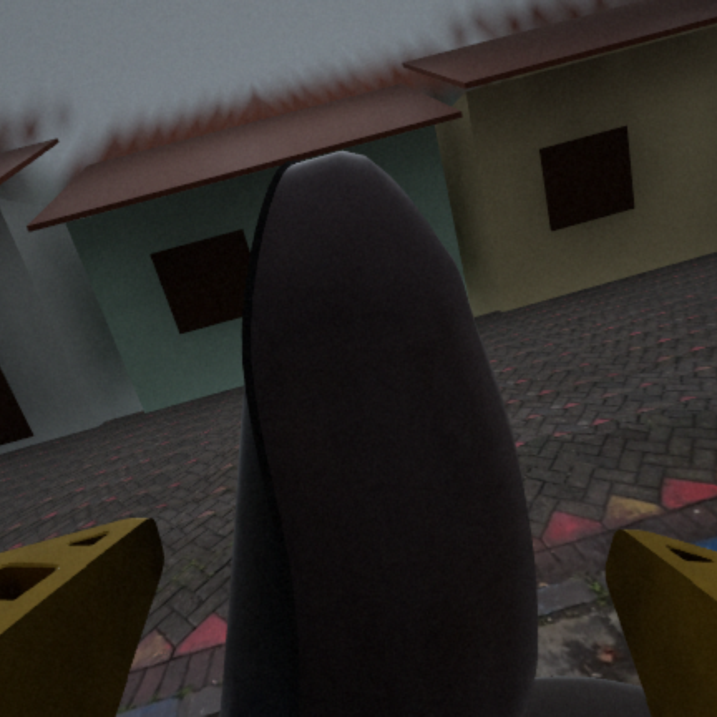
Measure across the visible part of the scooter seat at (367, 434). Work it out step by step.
Real size ~ 6.4 cm
Endpoints: (241, 434), (512, 434)
Apparent size = 512 - 241 = 271 px
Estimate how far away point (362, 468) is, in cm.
7.7
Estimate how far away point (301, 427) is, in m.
0.07
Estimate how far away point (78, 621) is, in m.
0.07
